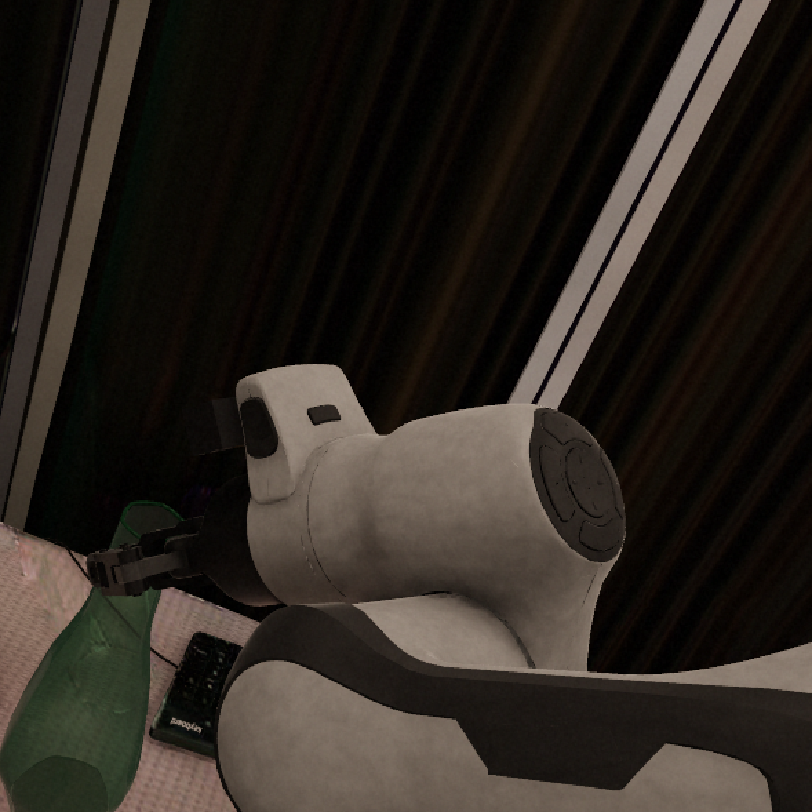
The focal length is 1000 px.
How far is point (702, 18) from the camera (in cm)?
102.7
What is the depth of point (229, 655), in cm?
103.1
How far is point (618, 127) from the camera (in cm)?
109.2
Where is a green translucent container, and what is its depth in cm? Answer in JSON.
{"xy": [57, 793], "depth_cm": 67.1}
